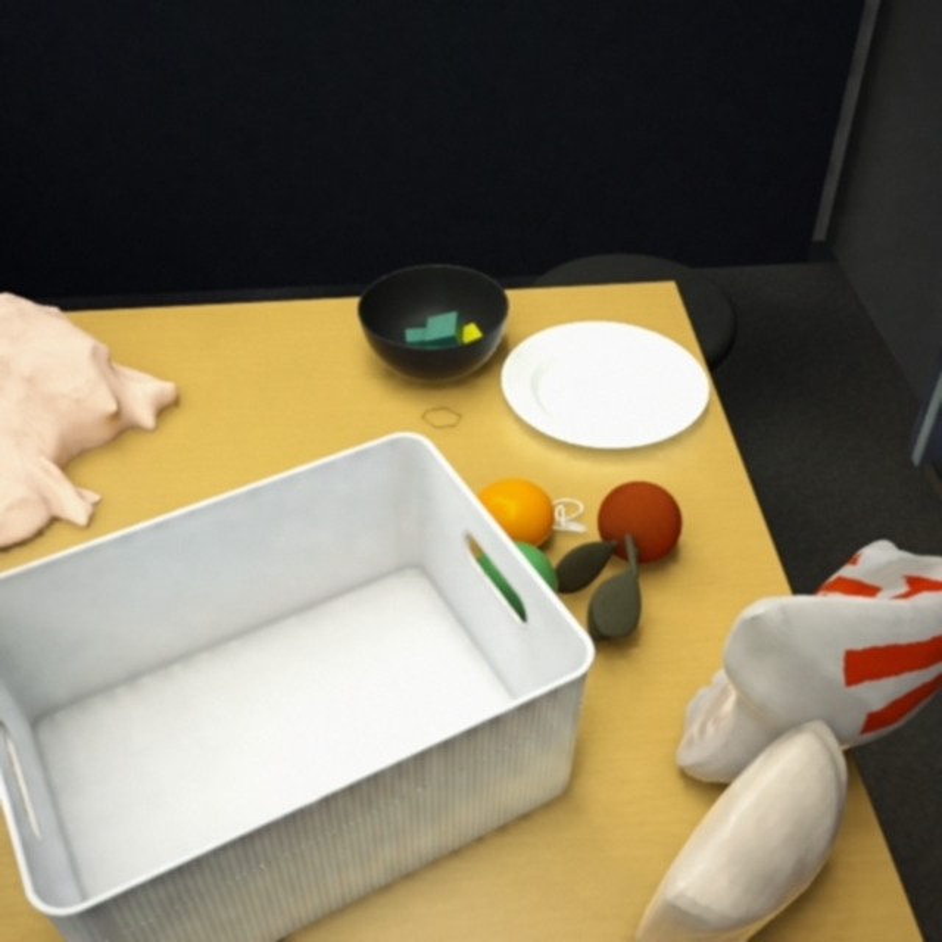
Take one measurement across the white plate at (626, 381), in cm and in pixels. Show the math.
Real size: about 22.4 cm
Opposite edges: (502, 384), (707, 384)
Apparent size = 707 - 502 = 205 px
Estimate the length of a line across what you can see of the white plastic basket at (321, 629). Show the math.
Real size: about 32.3 cm
Opposite edges: (212, 497), (356, 900)
Apparent size = sqrt((356 - 212)^2 + (900 - 497)^2) = 428 px
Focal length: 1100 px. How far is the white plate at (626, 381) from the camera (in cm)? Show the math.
Distance = focal length * real size / apparent size = 1100 * 22.4 / 205 = 120.2 cm
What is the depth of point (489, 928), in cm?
77.1
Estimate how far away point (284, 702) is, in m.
0.913
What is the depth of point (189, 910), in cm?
68.2
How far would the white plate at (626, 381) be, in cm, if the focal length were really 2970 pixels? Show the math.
Distance = focal length * real size / apparent size = 2970 * 22.4 / 205 = 324.5 cm
